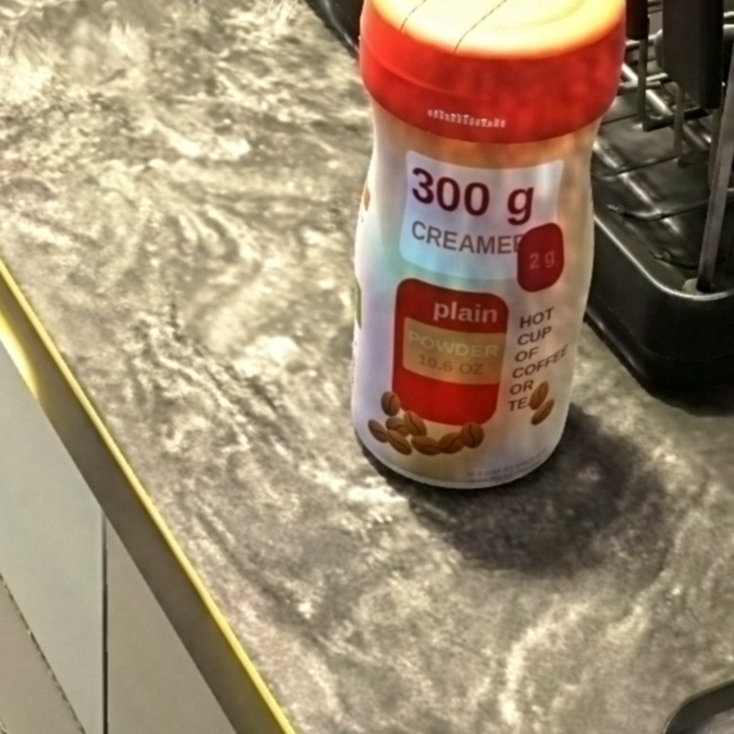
The spot at pixel (x=30, y=698) is how far from the camera?
A. 996 mm
B. 1835 mm
C. 294 mm
D. 541 mm
-> A.
The spot at pixel (x=374, y=167) is how far from the camera?
A. 165 mm
B. 337 mm
C. 686 mm
-> C.
The spot at pixel (x=150, y=320) is how far from the camera?
A. 1515 mm
B. 220 mm
C. 796 mm
D. 419 mm
-> C.
The spot at pixel (x=530, y=418) is how far from the camera?
A. 2419 mm
B. 722 mm
C. 1321 mm
D. 394 mm
-> B.
The spot at pixel (x=432, y=167) is how far from the camera?
A. 658 mm
B. 457 mm
C. 318 mm
-> A.
